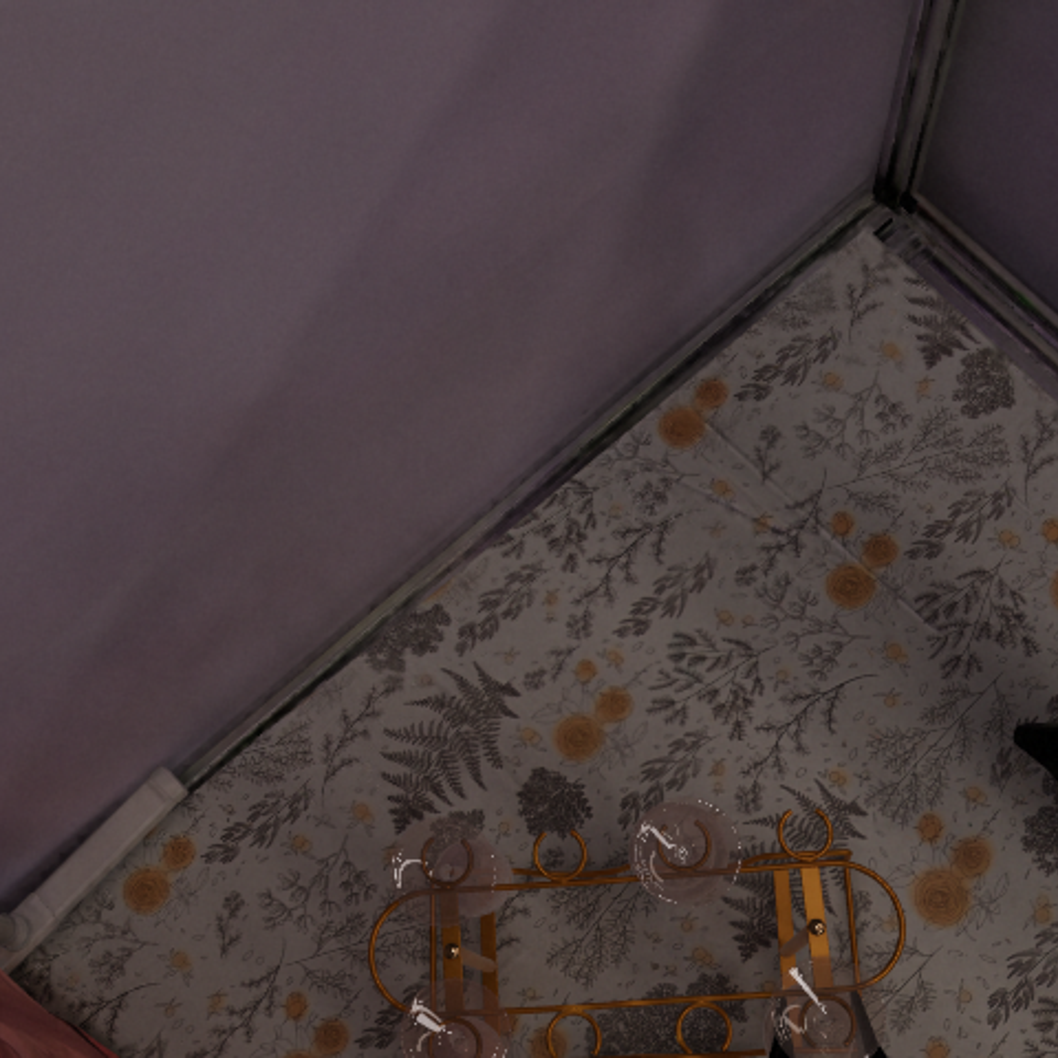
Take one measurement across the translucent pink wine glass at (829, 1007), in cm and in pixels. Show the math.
True size ≈ 7.0 cm
Edges: (769, 1007), (886, 1007)
Size in pixels = 886 - 769 = 117 px
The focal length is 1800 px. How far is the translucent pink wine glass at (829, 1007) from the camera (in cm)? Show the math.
Distance from the camera = focal length × true size / size in pixels = 1800 × 7.0 / 117 = 107.7 cm
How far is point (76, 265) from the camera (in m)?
0.910
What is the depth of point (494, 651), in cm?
155.4
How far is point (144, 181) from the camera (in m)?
0.896
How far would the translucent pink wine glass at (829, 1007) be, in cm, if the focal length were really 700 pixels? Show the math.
Distance from the camera = focal length × true size / size in pixels = 700 × 7.0 / 117 = 41.9 cm
